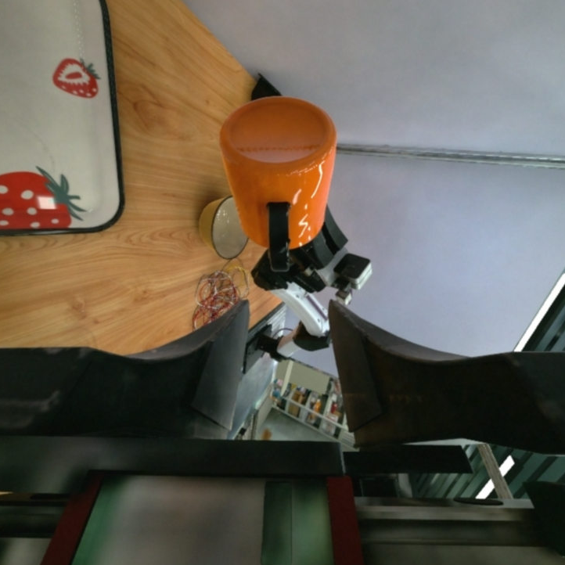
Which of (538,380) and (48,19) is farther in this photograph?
(48,19)

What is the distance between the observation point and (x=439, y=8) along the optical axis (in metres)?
0.26

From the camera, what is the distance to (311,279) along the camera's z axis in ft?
1.24

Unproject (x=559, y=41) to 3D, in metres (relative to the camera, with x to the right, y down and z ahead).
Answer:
(0.360, -0.312, 0.272)

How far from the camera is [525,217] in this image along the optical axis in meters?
0.69

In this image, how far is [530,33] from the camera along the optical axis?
267mm

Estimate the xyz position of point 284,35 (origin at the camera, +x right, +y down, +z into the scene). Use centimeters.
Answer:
(0.4, -39.4, 34.1)

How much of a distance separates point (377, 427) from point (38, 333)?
0.38 meters

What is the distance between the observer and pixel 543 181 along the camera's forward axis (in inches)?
25.67

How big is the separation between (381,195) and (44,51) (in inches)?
35.20

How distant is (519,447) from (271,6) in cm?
48.4

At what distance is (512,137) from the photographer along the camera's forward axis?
0.55 meters

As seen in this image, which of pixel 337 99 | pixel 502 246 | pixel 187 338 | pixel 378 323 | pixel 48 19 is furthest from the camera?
pixel 378 323

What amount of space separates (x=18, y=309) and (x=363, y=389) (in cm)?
36.2

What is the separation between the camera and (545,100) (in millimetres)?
387

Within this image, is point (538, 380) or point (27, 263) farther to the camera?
point (27, 263)

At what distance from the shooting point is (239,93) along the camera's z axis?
1.460 ft
